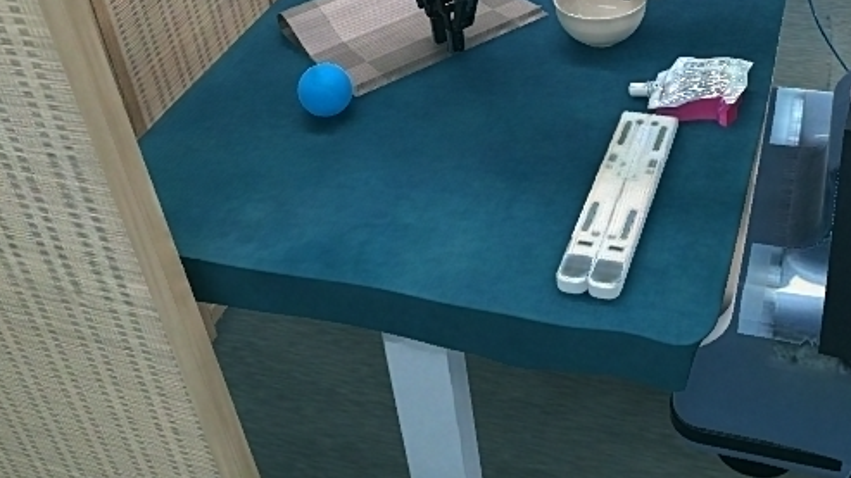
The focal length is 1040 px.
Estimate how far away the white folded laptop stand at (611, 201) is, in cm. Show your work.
True size ≈ 6.4 cm
Opposite edges: (588, 193), (647, 214)
Size in pixels = √((647 - 588)² + (214 - 193)²) = 63 px
Distance = focal length × true size / size in pixels = 1040 × 6.4 / 63 = 105.7 cm
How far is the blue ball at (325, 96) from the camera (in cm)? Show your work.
True size ≈ 6.3 cm
Opposite edges: (325, 63), (325, 117)
Size in pixels = 117 - 63 = 54 px
Distance = focal length × true size / size in pixels = 1040 × 6.3 / 54 = 121.3 cm
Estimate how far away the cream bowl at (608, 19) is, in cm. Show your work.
True size ≈ 10.9 cm
Opposite edges: (555, 10), (645, 10)
Size in pixels = 645 - 555 = 90 px
Distance = focal length × true size / size in pixels = 1040 × 10.9 / 90 = 126.0 cm
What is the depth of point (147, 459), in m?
1.232
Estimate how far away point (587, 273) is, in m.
0.960
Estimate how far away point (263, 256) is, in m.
1.048
